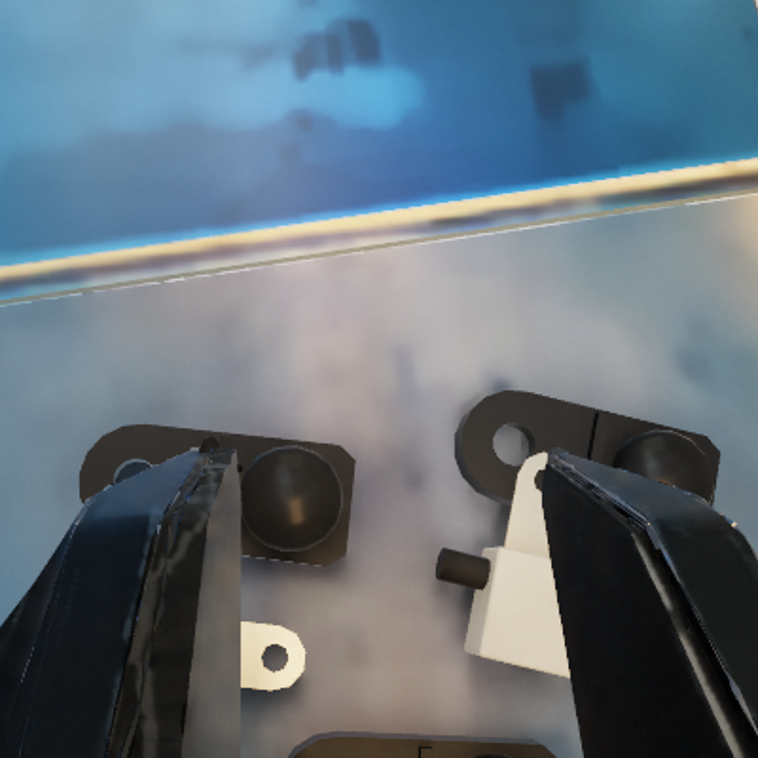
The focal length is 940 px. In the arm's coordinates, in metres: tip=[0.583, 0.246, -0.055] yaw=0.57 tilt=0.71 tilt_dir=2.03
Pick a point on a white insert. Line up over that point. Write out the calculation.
White insert: pixel (262, 637)
Spot straight below the gripper: (337, 499)
Offset right in the picture: about -0.011 m
Offset up in the picture: about -0.020 m
Picture right, in the arm's axes = (cos(yaw), sin(yaw)) = (cos(0.57), sin(0.57)) = (0.842, 0.540)
Picture up, in the arm's axes = (-sin(yaw), cos(yaw)) = (-0.540, 0.842)
Move = offset right * picture right + offset up * picture up = -0.011 * (0.842, 0.540) + (-0.020) * (-0.540, 0.842) = (0.002, -0.023) m
Goal = tip + move = (0.583, 0.246) + (0.002, -0.023) = (0.585, 0.223) m
Length of the move = sqrt(0.002^2 + (-0.023)^2) = 0.023 m
Lined up already (within 0.02 m)? 0.023 >= 0.02, so no
